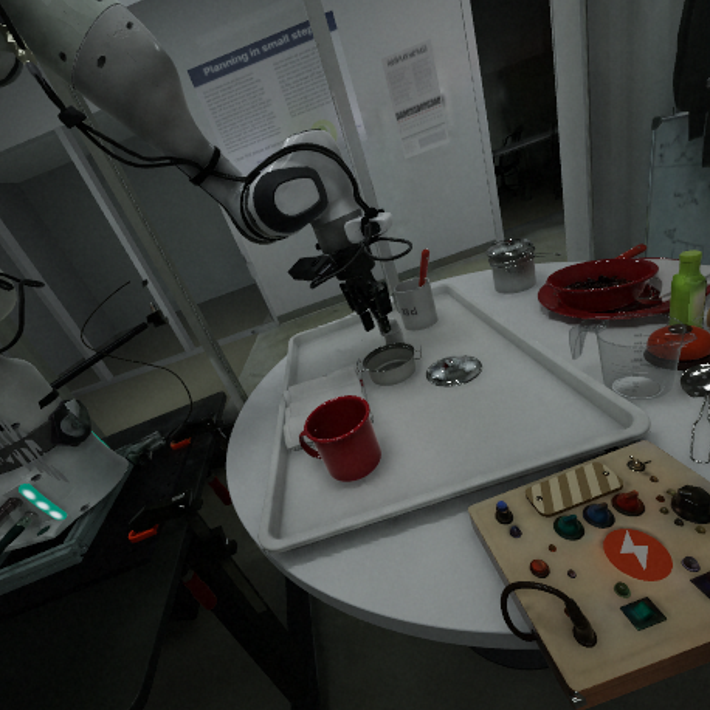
Could a parallel gripper set to 5 centimetres close around the silver pot located at [389, 365]? (yes/no) no
Need depth of the red bowl located at [589, 303] from the camera. 60.8 centimetres
